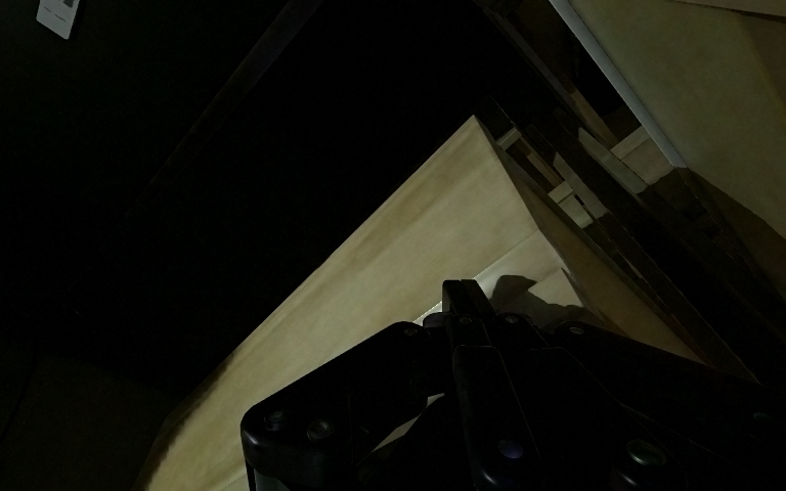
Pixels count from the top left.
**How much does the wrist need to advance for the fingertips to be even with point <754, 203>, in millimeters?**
74

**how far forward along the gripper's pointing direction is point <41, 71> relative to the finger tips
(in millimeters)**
224

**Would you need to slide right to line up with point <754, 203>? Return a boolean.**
True

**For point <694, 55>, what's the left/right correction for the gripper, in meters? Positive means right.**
0.096

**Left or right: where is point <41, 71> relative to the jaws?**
left

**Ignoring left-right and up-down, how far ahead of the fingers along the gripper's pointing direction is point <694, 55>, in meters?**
0.015

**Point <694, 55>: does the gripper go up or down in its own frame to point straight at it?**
up

